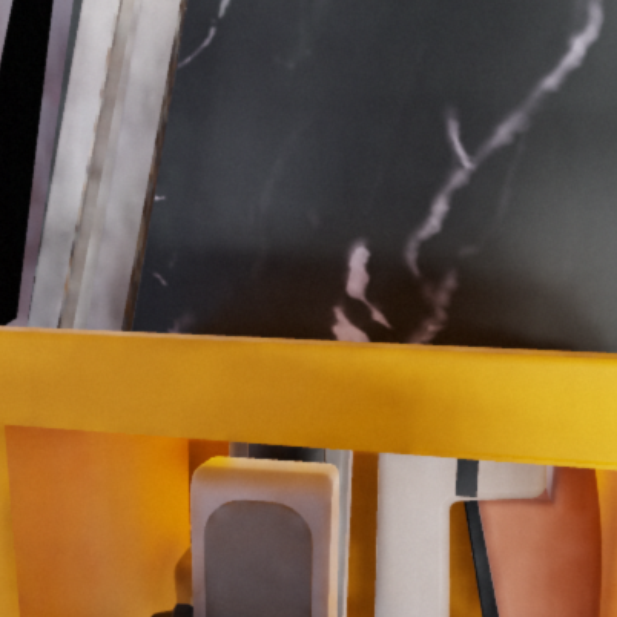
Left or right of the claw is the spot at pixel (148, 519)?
Left
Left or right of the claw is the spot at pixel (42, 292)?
Left
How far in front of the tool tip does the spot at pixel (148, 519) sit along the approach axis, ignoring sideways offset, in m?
Roughly 0.027 m
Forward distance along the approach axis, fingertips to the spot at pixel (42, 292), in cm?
Roughly 11.2 cm
